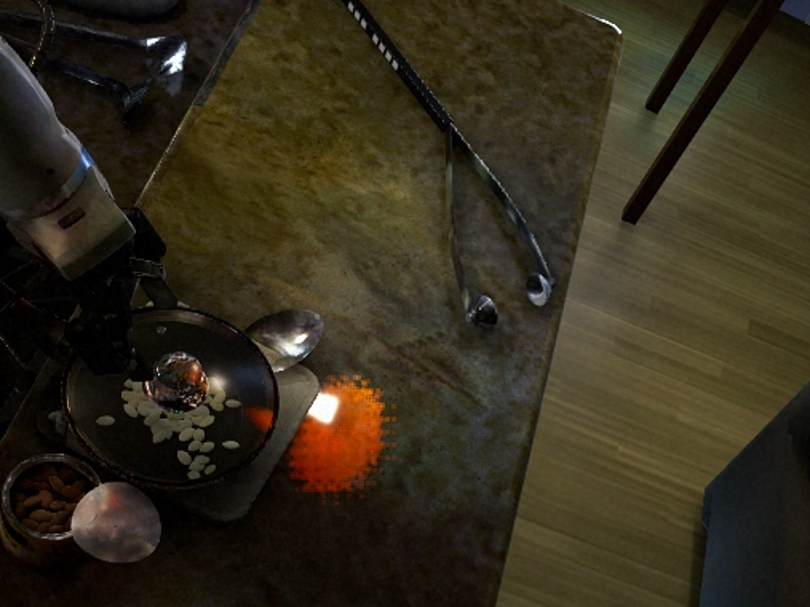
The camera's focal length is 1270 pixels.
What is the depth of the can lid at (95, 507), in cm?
102.8
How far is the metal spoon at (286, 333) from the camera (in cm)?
131.4
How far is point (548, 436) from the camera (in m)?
2.770
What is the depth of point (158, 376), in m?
1.161
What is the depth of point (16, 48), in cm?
163.3
